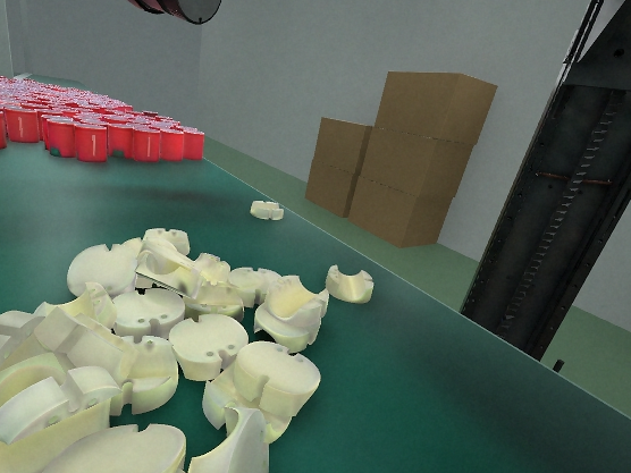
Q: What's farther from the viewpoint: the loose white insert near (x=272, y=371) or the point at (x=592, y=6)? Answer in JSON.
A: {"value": "point at (x=592, y=6)"}
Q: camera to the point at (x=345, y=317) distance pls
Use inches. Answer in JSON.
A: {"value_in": 6.5}
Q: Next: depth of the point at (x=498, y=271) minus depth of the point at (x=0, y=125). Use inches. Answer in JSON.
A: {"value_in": 14.2}
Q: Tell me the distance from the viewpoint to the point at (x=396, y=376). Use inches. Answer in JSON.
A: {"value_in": 5.3}
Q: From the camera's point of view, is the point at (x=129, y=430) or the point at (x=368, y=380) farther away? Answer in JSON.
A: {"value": "point at (x=368, y=380)"}
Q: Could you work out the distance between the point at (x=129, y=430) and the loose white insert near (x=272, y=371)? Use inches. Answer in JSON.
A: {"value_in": 1.7}
